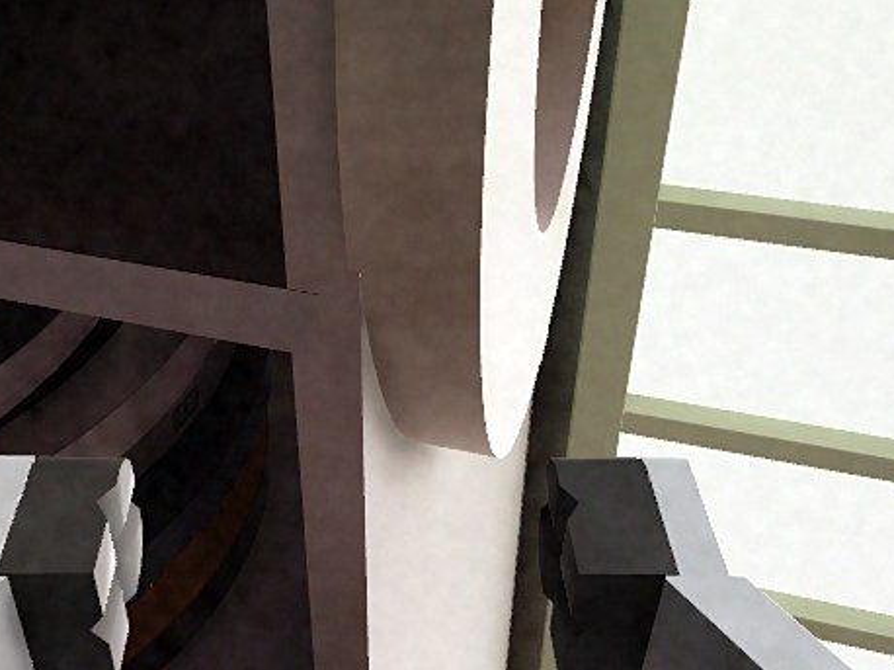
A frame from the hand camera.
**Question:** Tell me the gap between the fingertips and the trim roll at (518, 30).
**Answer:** About 12.1cm

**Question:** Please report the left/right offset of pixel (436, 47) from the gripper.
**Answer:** Right 1.6cm

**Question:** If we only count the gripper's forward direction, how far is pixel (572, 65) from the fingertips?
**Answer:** About 34.1cm

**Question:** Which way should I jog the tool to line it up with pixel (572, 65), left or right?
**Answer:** Right

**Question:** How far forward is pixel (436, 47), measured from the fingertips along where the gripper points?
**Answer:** About 8.6cm

